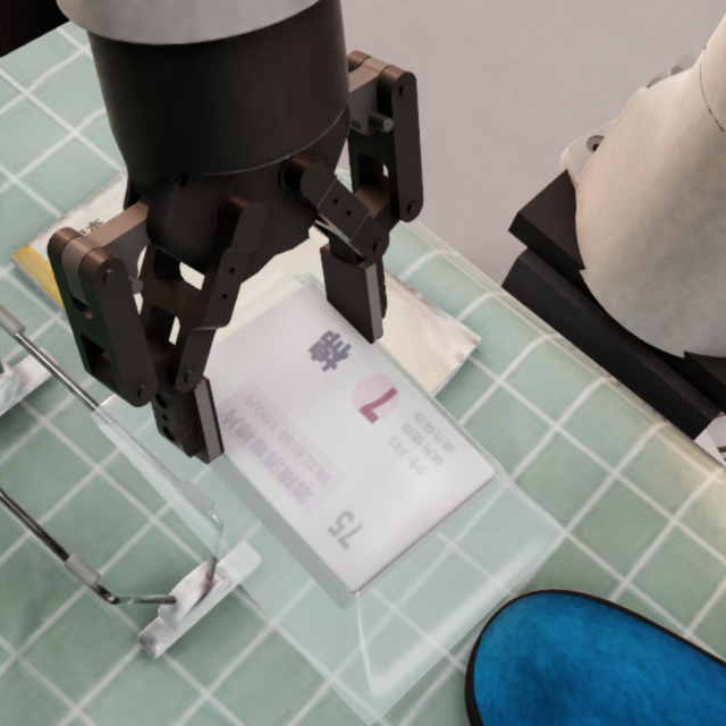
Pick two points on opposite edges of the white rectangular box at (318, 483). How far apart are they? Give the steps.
Real size ≈ 9.8 cm
Edge pixels: (229, 572), (420, 384)
Size in the image = √((420 − 229)² + (572 − 384)²) = 268 px
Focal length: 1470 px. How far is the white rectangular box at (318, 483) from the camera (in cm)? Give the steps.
Distance = focal length × real size / size in the image = 1470 × 9.8 / 268 = 53.8 cm
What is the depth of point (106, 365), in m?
0.472
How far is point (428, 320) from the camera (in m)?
0.793
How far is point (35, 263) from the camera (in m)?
0.779
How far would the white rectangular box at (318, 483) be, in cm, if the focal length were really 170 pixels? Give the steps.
Distance = focal length × real size / size in the image = 170 × 9.8 / 268 = 6.2 cm
